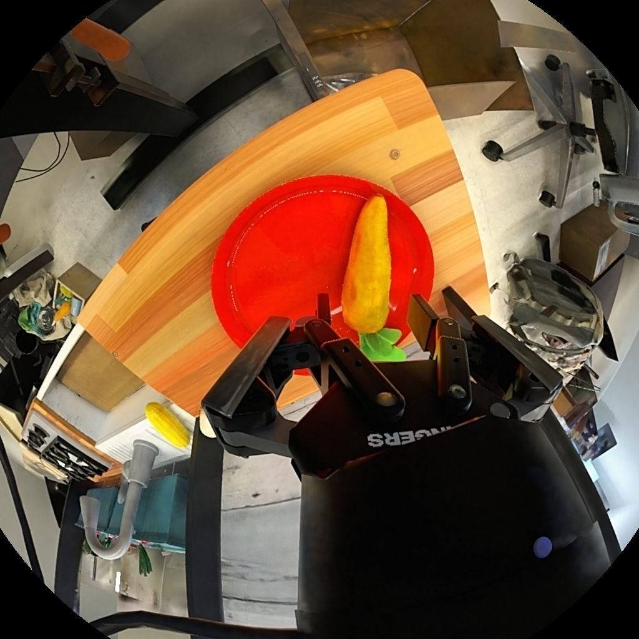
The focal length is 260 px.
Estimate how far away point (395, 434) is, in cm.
7.0
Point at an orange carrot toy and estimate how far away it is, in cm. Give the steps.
Position in the image: (367, 307)
Edge pixels: (343, 283), (389, 277)
Apparent size = √((389 − 343)² + (283 − 277)²) = 46 px
Real size ≈ 3.5 cm
Depth = focal length × real size / apparent size = 260 × 3.5 / 46 = 19.8 cm
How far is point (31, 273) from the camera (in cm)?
18.3
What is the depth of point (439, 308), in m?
0.254
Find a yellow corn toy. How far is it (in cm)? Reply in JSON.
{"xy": [170, 422], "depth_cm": 28.0}
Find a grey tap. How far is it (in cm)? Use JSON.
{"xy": [133, 496], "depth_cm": 26.3}
